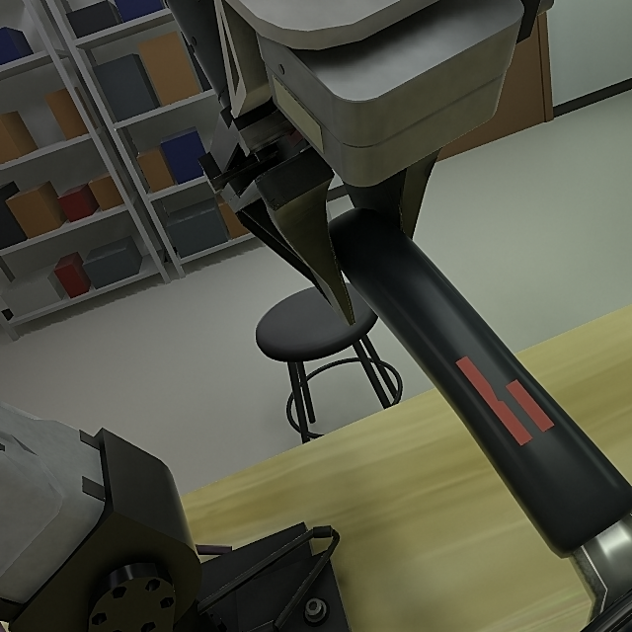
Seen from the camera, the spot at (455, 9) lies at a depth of 9.4 cm.
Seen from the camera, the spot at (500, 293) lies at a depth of 191.4 cm.
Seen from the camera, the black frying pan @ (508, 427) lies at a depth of 15.4 cm.
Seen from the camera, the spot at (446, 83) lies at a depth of 9.3 cm.
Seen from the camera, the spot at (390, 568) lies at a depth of 32.0 cm.
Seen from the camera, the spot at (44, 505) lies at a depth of 19.3 cm.
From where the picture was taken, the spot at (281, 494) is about 40.0 cm away.
